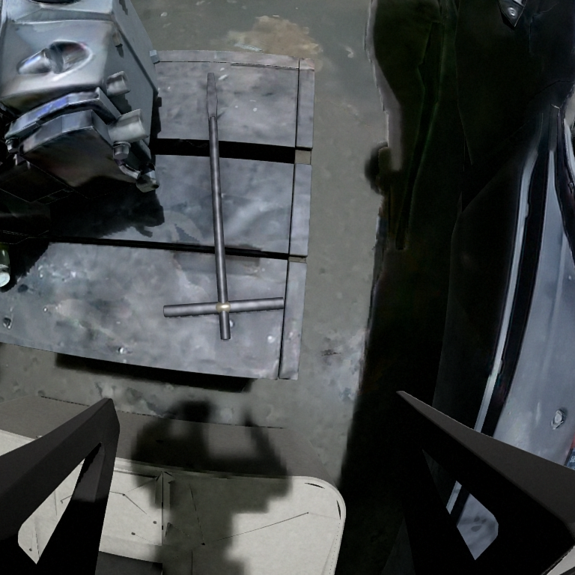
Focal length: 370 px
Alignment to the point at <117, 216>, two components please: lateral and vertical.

3.9in to the left, 0.8in up

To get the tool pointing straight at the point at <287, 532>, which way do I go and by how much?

1.6in to the right, 11.0in down

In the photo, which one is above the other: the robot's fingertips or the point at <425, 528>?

The robot's fingertips

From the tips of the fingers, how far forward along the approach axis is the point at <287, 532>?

About 4.1in

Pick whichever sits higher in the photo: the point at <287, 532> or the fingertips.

The fingertips

